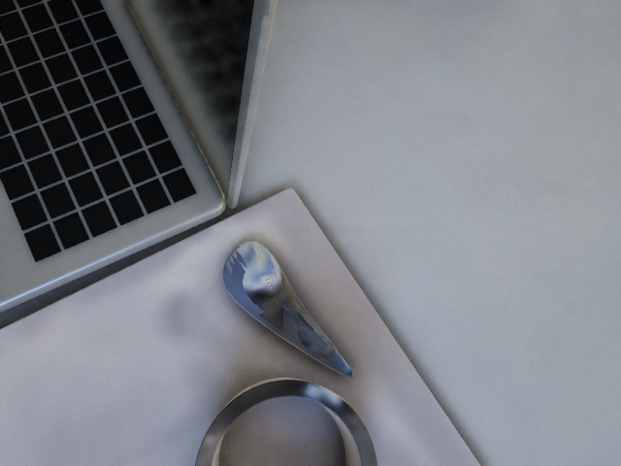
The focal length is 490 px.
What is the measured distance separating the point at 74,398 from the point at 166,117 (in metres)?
0.178

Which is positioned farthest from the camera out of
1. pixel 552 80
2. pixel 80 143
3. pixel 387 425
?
pixel 552 80

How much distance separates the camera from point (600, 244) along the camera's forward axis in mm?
342

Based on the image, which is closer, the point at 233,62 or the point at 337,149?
the point at 233,62

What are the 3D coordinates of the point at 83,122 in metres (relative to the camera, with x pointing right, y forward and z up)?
(-0.144, 0.311, 0.070)

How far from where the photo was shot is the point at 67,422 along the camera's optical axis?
27.1cm

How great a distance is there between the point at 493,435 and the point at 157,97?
0.993ft

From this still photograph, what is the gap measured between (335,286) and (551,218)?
0.539ft

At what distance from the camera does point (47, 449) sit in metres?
0.266

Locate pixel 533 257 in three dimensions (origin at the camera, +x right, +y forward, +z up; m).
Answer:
(0.152, 0.334, -0.017)

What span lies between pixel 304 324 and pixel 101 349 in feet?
0.388

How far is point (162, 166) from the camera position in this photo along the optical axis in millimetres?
309

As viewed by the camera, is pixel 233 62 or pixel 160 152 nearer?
pixel 233 62

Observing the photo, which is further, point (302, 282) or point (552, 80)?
point (552, 80)

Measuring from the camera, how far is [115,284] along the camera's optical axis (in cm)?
29.3

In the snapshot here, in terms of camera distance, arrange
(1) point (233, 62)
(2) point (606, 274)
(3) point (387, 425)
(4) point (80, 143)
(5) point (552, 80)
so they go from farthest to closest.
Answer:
(5) point (552, 80)
(2) point (606, 274)
(4) point (80, 143)
(3) point (387, 425)
(1) point (233, 62)

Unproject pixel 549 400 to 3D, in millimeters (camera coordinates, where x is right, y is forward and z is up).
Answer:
(152, 309, -106)

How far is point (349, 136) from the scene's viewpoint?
0.344 m

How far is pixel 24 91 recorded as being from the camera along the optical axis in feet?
1.030

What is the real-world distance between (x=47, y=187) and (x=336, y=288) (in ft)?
0.618

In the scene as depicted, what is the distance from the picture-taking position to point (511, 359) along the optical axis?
31.4 centimetres

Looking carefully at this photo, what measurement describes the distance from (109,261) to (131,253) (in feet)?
0.045

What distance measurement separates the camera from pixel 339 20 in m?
0.369
